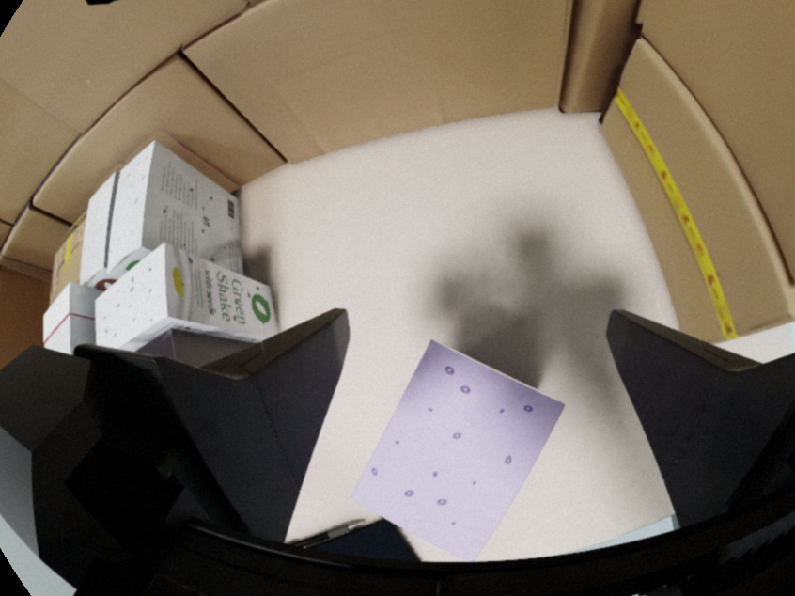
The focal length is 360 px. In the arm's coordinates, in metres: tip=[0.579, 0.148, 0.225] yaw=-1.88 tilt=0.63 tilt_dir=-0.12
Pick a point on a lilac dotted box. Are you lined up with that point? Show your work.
Lilac dotted box: at (414, 471)
Where the gripper would land if lowered vertically: (494, 355)
Error right in the picture ≈ -0.043 m
Error up in the picture ≈ -0.073 m
Picture right, in the arm's axes = (cos(yaw), sin(yaw)) = (cos(-1.88), sin(-1.88)) = (-0.304, -0.953)
Picture up, in the arm's axes = (-sin(yaw), cos(yaw)) = (0.953, -0.304)
Move = error right × picture right + error up × picture up = -0.043 × (-0.304, -0.953) + (-0.073) × (0.953, -0.304) = (-0.056, 0.063) m
New position = tip + move = (0.579, 0.148) + (-0.056, 0.063) = (0.523, 0.211) m
Distance to move = √((-0.056)² + 0.063²) = 0.084 m
Lined up (within 0.02 m)? 0.084 ≥ 0.02, so no
